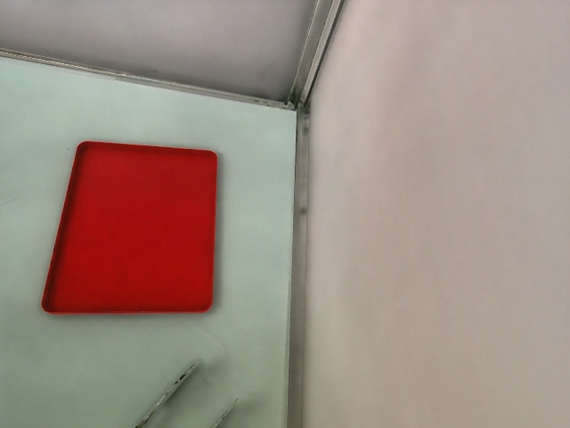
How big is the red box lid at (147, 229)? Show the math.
Real span ≈ 20.4 cm
Opposite edges: (58, 227), (214, 232)
Span in the image = sqrt((214 - 58)^2 + (232 - 227)^2) = 156 px
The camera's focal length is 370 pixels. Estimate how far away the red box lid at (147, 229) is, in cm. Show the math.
Depth = focal length * real span / span in the image = 370 * 20.4 / 156 = 48.4 cm
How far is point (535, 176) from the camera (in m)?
0.164
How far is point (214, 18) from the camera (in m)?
0.583
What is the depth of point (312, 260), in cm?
53.5
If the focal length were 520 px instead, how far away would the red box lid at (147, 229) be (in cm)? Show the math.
Depth = focal length * real span / span in the image = 520 * 20.4 / 156 = 68.0 cm
